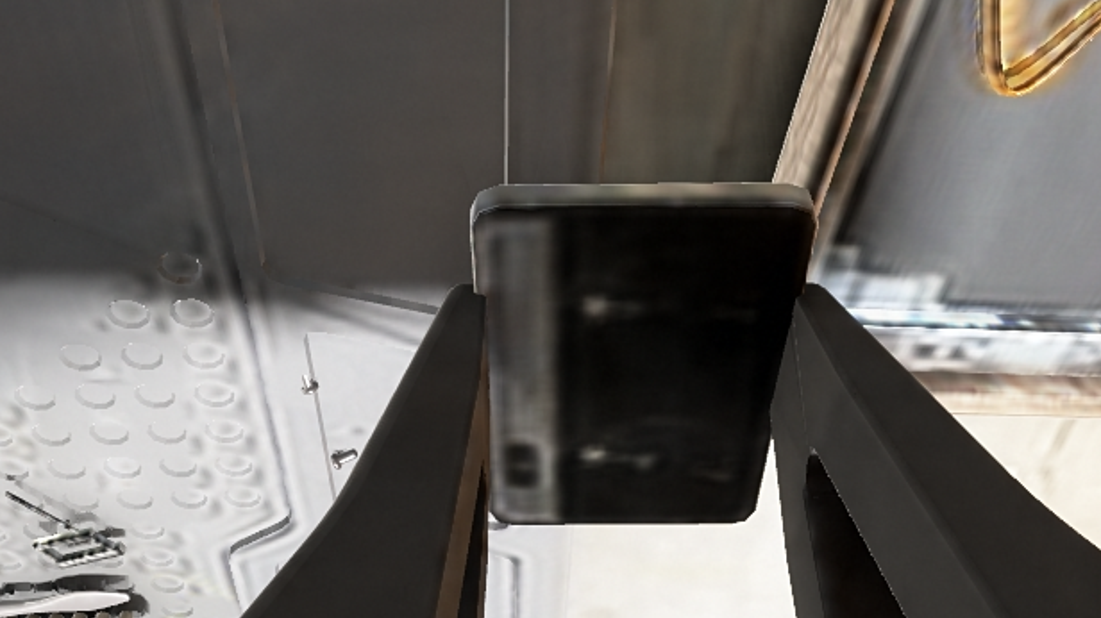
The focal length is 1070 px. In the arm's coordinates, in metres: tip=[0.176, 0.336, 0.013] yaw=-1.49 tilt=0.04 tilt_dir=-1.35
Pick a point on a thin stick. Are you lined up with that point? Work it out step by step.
Thin stick: at (81, 602)
Spot straight below the gripper: (603, 139)
Gap right in the picture ≈ -0.084 m
Gap up in the picture ≈ -0.094 m
Picture right, in the arm's axes = (cos(yaw), sin(yaw)) = (cos(-1.49), sin(-1.49)) = (0.081, -0.997)
Picture up, in the arm's axes = (-sin(yaw), cos(yaw)) = (0.997, 0.081)
Move = gap right × picture right + gap up × picture up = -0.084 × (0.081, -0.997) + (-0.094) × (0.997, 0.081) = (-0.101, 0.076) m
Goal = tip + move = (0.176, 0.336) + (-0.101, 0.076) = (0.075, 0.412) m
Distance to move = √((-0.101)² + 0.076²) = 0.126 m
Lined up (within 0.02 m)? 0.126 ≥ 0.02, so no
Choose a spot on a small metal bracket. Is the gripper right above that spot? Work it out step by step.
Small metal bracket: at (65, 561)
Spot straight below the gripper: (603, 139)
Gap right in the picture ≈ -0.083 m
Gap up in the picture ≈ -0.081 m
Picture right, in the arm's axes = (cos(yaw), sin(yaw)) = (cos(-1.49), sin(-1.49)) = (0.081, -0.997)
Picture up, in the arm's axes = (-sin(yaw), cos(yaw)) = (0.997, 0.081)
Move = gap right × picture right + gap up × picture up = -0.083 × (0.081, -0.997) + (-0.081) × (0.997, 0.081) = (-0.087, 0.076) m
Goal = tip + move = (0.176, 0.336) + (-0.087, 0.076) = (0.089, 0.412) m
Distance to move = √((-0.087)² + 0.076²) = 0.116 m
Lined up (within 0.02 m)? 0.116 ≥ 0.02, so no
